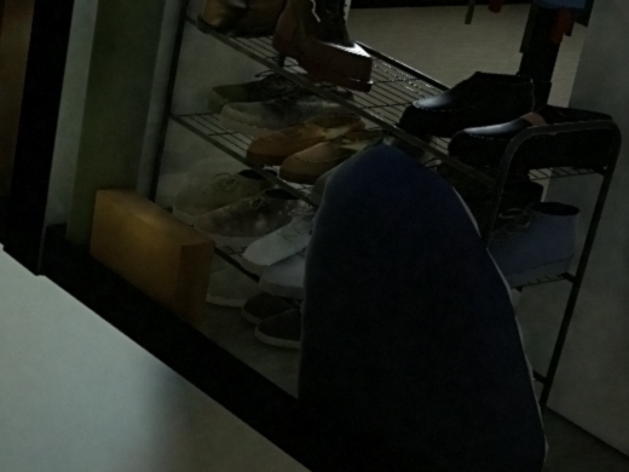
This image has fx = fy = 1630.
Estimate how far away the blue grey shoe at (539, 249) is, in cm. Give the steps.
True size ≈ 13.1 cm
Edge pixels: (527, 207), (547, 275)
Apparent size = √((547 − 527)² + (275 − 207)²) = 71 px
Depth = focal length × true size / apparent size = 1630 × 13.1 / 71 = 300.7 cm
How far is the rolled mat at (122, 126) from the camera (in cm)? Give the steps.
True size ≈ 12.4 cm
Edge pixels: (82, 121), (146, 129)
Apparent size = √((146 − 82)² + (129 − 121)²) = 64 px
Depth = focal length × true size / apparent size = 1630 × 12.4 / 64 = 315.8 cm
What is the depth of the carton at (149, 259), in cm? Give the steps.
True size ≈ 15.3 cm
Edge pixels: (133, 284), (177, 217)
Apparent size = √((177 − 133)² + (284 − 217)²) = 80 px
Depth = focal length × true size / apparent size = 1630 × 15.3 / 80 = 311.7 cm
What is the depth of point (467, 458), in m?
2.521
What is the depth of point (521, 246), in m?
2.823
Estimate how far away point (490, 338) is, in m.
2.491
